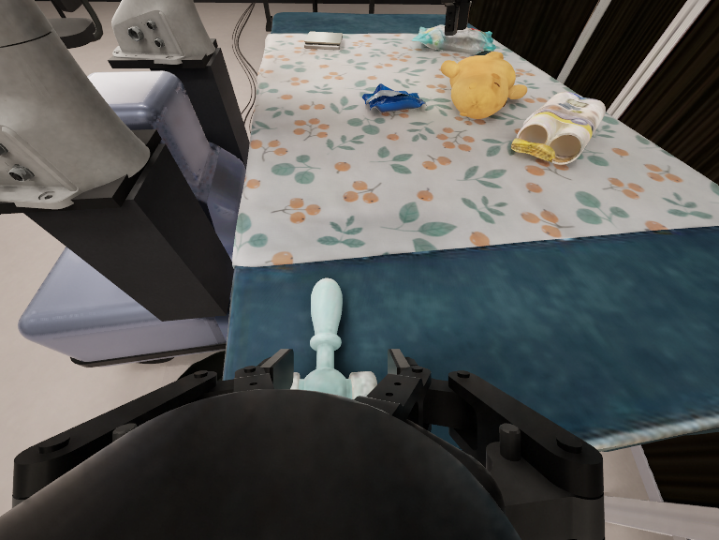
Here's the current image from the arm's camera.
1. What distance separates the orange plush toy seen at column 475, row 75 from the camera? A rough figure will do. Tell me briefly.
Roughly 20 inches from the viewpoint.
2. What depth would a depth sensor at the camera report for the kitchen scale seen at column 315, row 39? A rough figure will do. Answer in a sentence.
Its depth is about 29 inches.
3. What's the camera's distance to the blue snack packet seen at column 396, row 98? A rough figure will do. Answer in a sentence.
That's 20 inches.
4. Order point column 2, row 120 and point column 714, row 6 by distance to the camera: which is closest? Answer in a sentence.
Point column 2, row 120 is the nearer one.
